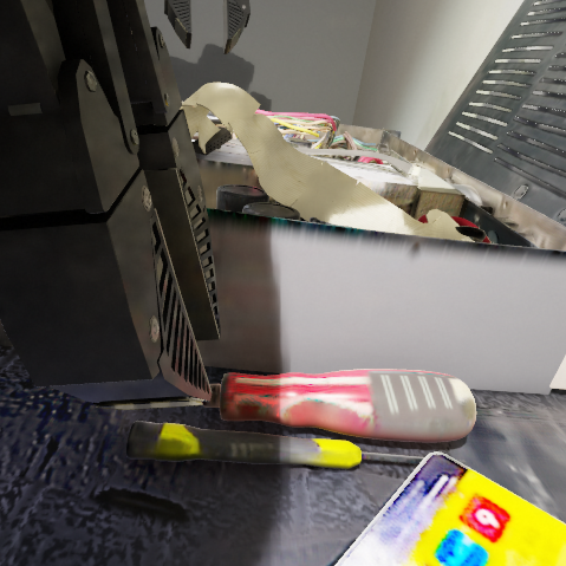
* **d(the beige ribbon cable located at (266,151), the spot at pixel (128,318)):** 7.5 in
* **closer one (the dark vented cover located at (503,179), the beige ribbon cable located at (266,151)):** the beige ribbon cable
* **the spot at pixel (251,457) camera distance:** 6.7 in
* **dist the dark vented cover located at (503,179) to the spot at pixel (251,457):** 14.7 in
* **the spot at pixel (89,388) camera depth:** 3.7 in
